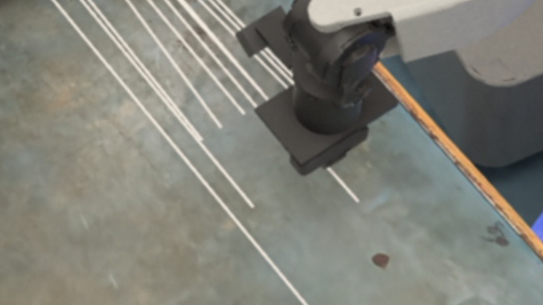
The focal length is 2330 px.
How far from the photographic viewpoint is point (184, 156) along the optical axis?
206.8cm

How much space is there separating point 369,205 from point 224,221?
12.8 cm

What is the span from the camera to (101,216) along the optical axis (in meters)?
2.040

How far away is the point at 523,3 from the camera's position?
1.845 meters

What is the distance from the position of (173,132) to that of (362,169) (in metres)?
0.173

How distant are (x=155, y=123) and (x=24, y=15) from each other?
0.573ft

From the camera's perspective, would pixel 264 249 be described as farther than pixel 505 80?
No

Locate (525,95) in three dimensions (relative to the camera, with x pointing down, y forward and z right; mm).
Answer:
(-70, 2834, 309)

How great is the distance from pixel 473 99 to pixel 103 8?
0.803 meters

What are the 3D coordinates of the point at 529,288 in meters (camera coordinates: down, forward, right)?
(0.116, 1.992, 0.220)

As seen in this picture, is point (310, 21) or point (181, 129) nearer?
point (310, 21)

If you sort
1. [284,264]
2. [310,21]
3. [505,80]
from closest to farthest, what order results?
1. [310,21]
2. [284,264]
3. [505,80]

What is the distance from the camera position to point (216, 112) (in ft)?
6.873

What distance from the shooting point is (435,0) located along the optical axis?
178.9 centimetres

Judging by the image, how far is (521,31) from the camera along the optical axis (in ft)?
9.323

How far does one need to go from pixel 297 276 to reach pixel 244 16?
0.278 meters

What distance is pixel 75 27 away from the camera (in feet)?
7.038

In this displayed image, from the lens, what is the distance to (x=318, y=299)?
6.535ft

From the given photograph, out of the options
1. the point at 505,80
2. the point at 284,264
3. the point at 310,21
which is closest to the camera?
the point at 310,21

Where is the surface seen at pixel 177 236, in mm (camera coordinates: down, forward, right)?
(73, 2028, -82)

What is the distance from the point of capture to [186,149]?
6.807 feet

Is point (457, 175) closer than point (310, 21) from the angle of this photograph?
No

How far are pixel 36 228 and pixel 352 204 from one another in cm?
27.7
